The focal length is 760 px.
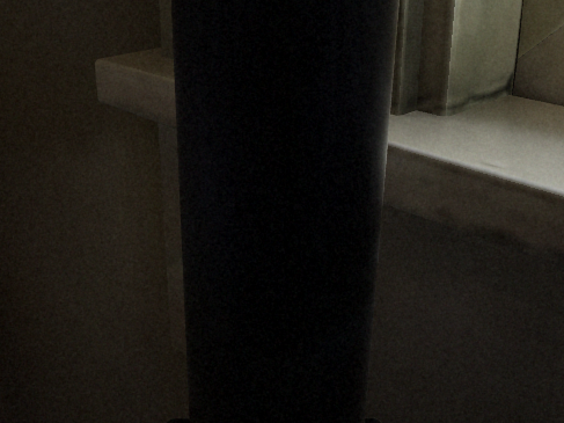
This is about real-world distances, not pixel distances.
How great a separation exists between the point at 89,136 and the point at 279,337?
0.39 m

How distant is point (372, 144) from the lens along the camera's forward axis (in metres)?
0.10

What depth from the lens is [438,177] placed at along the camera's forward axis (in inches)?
9.19

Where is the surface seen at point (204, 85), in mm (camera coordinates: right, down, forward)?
(-9, -15, 89)

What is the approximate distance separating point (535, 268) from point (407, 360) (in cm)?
7.3

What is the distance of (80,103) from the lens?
18.33 inches

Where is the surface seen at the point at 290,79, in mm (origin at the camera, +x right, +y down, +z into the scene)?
(1, -15, 86)

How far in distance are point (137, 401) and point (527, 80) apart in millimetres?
348

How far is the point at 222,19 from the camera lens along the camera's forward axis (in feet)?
0.28

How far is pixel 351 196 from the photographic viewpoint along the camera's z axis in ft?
0.31

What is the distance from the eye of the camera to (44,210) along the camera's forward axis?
1.791 feet

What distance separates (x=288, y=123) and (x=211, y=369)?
40 mm

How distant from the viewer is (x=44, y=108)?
50.2cm

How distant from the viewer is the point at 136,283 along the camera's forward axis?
47.8 centimetres

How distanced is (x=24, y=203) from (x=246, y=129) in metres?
0.52

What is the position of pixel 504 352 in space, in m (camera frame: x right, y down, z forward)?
(0.076, 0.048, 0.265)

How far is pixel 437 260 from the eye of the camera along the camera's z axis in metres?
0.27
